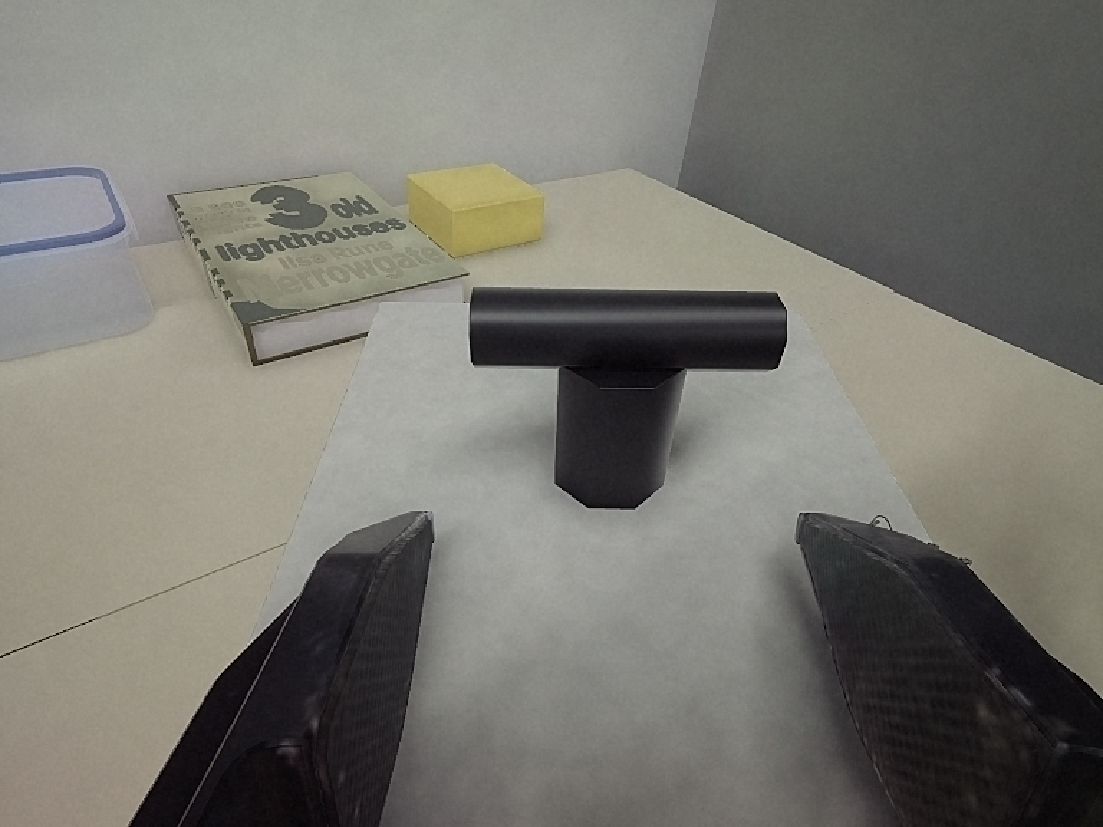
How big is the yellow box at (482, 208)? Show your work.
True size ≈ 13.7 cm
Endpoints: (409, 219), (544, 200)
Apparent size = √((544 − 409)² + (219 − 200)²) = 136 px
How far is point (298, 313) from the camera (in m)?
0.420
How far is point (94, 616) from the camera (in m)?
0.275
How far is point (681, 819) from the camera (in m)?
0.082
